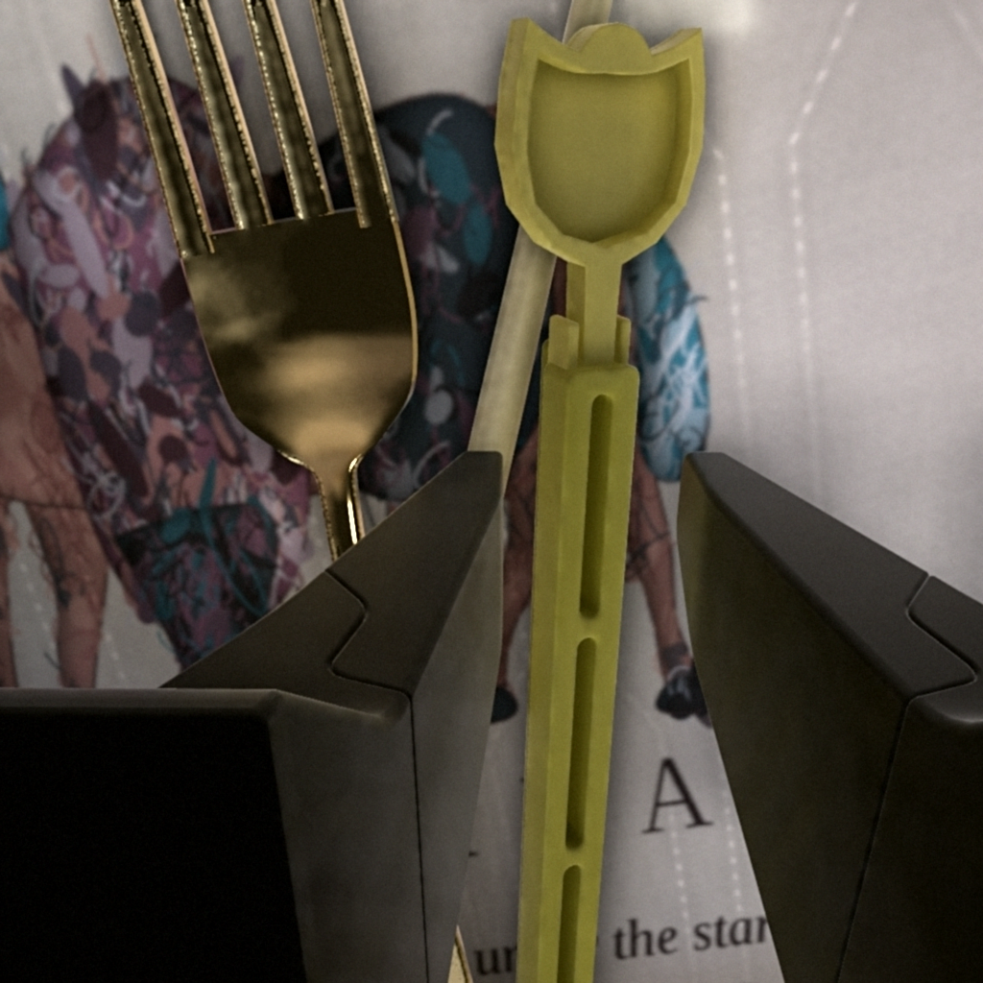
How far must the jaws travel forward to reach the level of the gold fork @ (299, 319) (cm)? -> 1.7cm
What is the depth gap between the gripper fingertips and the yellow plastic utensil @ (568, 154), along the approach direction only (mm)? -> 15mm
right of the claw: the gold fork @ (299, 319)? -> no
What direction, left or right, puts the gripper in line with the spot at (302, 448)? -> left
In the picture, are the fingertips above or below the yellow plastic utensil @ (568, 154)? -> below
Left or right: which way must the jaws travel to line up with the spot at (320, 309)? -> left
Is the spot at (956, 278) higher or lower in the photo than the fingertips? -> higher
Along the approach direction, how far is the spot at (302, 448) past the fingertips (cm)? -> 1.2cm
